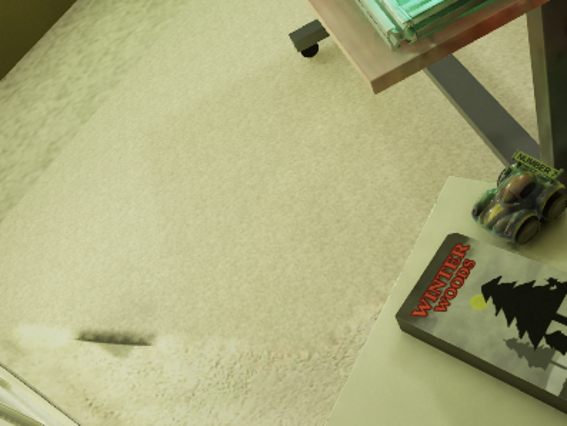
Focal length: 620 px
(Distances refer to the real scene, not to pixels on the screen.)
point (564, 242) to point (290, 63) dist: 1.7 meters
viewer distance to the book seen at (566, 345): 0.5 meters
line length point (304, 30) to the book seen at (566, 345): 1.7 meters
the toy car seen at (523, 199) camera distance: 0.6 meters
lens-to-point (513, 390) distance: 0.5 meters
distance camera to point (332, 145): 1.9 meters
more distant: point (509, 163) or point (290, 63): Point (290, 63)
